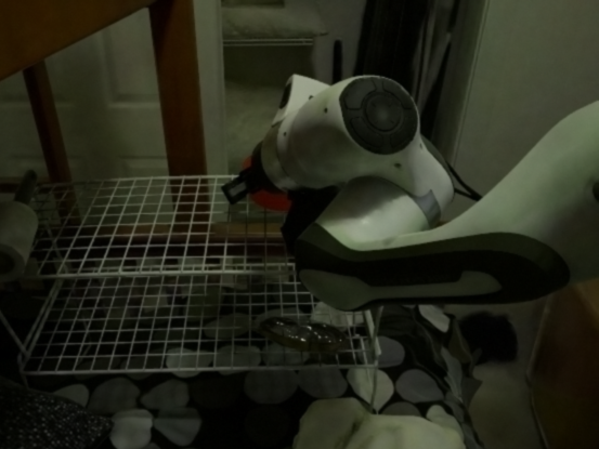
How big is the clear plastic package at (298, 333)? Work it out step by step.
Real size: about 16.8 cm
Edges: (243, 323), (349, 343)
Size in the image = sqrt((349 - 243)^2 + (343 - 323)^2) = 108 px
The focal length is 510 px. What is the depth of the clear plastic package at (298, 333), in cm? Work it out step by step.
Depth = focal length * real size / size in the image = 510 * 16.8 / 108 = 79.3 cm
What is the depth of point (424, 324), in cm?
113.9
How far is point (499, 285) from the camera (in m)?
0.339
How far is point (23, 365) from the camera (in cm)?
79.2
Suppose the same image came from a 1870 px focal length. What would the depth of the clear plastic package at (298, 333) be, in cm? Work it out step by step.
Depth = focal length * real size / size in the image = 1870 * 16.8 / 108 = 290.9 cm
